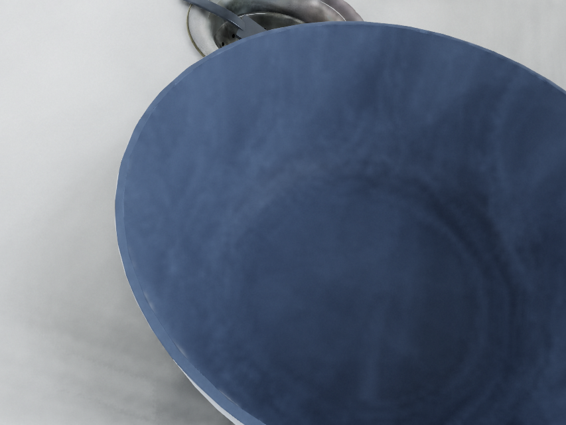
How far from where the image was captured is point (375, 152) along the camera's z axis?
0.240 m

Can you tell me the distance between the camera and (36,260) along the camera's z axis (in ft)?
0.693

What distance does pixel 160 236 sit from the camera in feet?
0.574

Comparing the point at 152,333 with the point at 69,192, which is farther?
the point at 69,192

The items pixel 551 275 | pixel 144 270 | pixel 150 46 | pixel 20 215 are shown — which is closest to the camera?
pixel 144 270

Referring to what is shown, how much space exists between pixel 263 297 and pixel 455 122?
11.1 centimetres

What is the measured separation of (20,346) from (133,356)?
3.8 cm

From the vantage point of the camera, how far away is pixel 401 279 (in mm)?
211

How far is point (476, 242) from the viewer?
0.223 metres

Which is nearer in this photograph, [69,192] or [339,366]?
[339,366]

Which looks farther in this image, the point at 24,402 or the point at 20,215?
the point at 20,215

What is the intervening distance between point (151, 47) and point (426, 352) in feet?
0.709

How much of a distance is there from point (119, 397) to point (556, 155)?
0.180 metres

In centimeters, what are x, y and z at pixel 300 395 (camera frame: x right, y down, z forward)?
(0.6, 6.2, 17.8)

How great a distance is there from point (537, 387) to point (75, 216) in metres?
0.188

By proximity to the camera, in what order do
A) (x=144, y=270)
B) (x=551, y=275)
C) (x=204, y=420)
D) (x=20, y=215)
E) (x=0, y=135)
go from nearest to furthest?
(x=144, y=270)
(x=204, y=420)
(x=551, y=275)
(x=20, y=215)
(x=0, y=135)

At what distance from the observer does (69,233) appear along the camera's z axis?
8.67 inches

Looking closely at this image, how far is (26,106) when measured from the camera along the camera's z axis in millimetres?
257

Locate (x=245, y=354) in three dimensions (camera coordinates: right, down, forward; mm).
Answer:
(-13, 50, 185)

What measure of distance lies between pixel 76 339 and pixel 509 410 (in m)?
0.151

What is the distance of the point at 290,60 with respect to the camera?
0.211m

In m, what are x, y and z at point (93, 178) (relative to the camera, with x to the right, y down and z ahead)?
(-0.085, -0.015, 0.238)

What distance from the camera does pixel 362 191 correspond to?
0.238 meters
